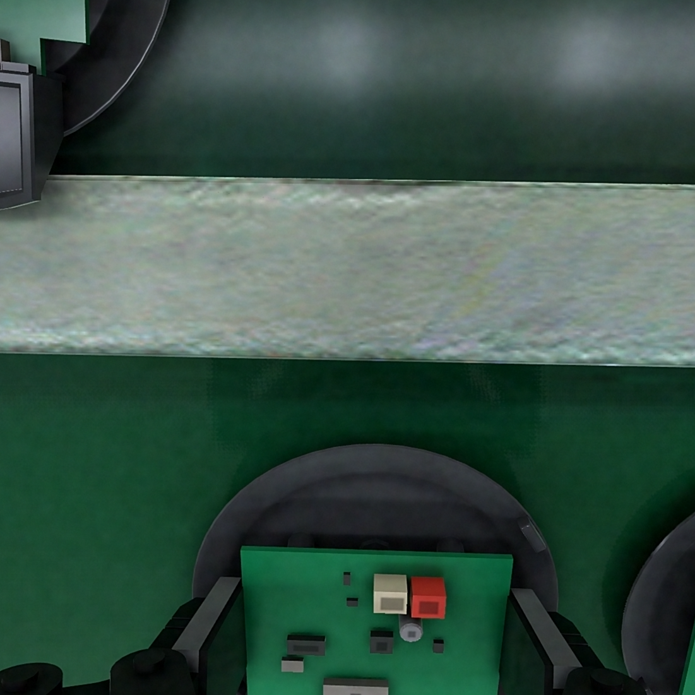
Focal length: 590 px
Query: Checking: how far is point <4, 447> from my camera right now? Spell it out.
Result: one hundred fifty-six millimetres
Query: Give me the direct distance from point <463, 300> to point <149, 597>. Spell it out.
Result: one hundred twenty-one millimetres
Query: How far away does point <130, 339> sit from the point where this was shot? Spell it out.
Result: one hundred thirty-six millimetres
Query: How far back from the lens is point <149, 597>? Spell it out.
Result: one hundred sixty-seven millimetres
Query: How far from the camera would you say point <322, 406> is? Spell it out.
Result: one hundred forty-eight millimetres
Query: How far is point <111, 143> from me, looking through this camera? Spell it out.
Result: one hundred twenty-nine millimetres
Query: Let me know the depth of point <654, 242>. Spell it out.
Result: one hundred twenty-three millimetres
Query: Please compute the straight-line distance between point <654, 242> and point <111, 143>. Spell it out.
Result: one hundred eighteen millimetres
